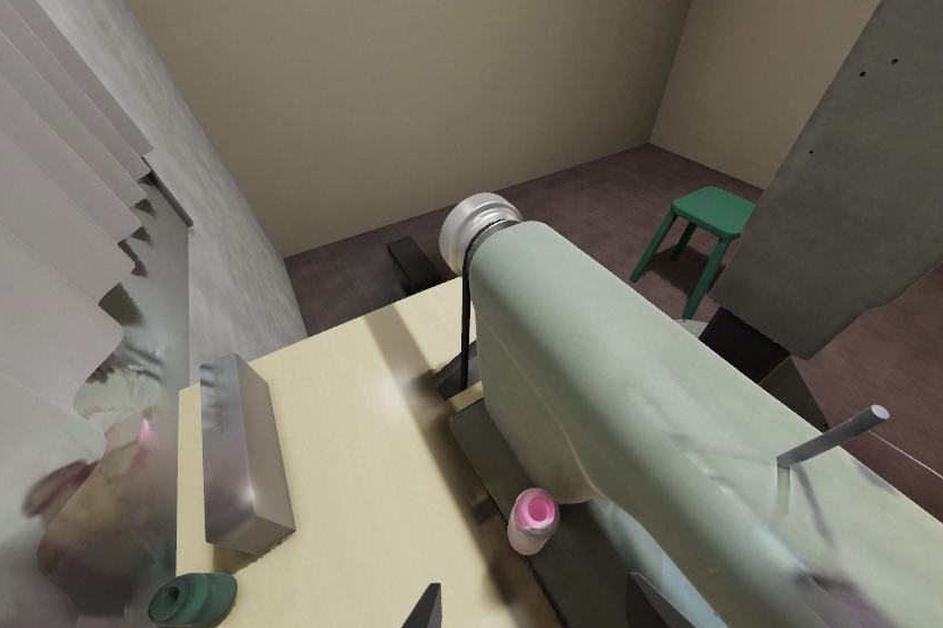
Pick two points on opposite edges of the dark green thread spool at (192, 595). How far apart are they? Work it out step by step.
True size ~ 3.9 cm
Opposite edges: (192, 573), (192, 626)
Size in pixels = 626 - 573 = 53 px
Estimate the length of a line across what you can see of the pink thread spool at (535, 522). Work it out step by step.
True size ~ 3.2 cm
Opposite edges: (511, 512), (554, 531)
Size in pixels = sqrt((554 - 511)**2 + (531 - 512)**2) = 47 px
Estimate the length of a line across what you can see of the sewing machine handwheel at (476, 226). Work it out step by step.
True size ~ 7.6 cm
Opposite edges: (444, 259), (504, 199)
Size in pixels = sqrt((504 - 444)**2 + (259 - 199)**2) = 85 px
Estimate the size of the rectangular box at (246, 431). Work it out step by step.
True size ~ 19.1 cm
Opposite edges: (244, 361), (251, 553)
Size in pixels = sqrt((251 - 244)**2 + (553 - 361)**2) = 192 px
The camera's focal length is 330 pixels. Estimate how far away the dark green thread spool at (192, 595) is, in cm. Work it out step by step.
Distance from the camera = focal length * true size / size in pixels = 330 * 3.9 / 53 = 24.3 cm
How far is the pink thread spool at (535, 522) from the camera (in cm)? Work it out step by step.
Distance from the camera = focal length * true size / size in pixels = 330 * 3.2 / 47 = 22.5 cm
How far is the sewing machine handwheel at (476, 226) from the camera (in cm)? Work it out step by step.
Distance from the camera = focal length * true size / size in pixels = 330 * 7.6 / 85 = 29.5 cm
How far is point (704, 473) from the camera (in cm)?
14.3
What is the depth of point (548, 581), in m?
0.289
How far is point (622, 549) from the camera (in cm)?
30.4
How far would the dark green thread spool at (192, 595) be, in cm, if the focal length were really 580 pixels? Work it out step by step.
Distance from the camera = focal length * true size / size in pixels = 580 * 3.9 / 53 = 42.7 cm
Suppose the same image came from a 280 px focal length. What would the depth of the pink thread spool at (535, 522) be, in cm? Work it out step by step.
Distance from the camera = focal length * true size / size in pixels = 280 * 3.2 / 47 = 19.1 cm
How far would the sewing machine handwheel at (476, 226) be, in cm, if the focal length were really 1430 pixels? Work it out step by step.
Distance from the camera = focal length * true size / size in pixels = 1430 * 7.6 / 85 = 127.9 cm
